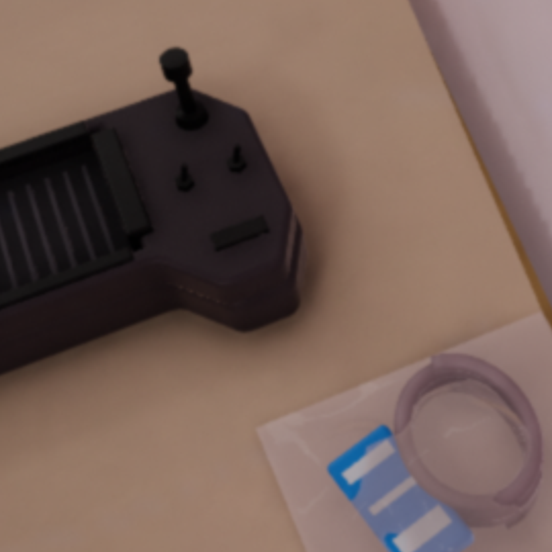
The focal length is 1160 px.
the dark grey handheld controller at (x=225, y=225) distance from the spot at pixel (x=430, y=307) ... 79 millimetres.
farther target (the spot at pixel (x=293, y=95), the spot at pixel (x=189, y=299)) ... The spot at pixel (x=293, y=95).
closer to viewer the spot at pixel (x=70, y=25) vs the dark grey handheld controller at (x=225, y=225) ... The dark grey handheld controller at (x=225, y=225).
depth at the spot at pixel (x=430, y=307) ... 418 millimetres.
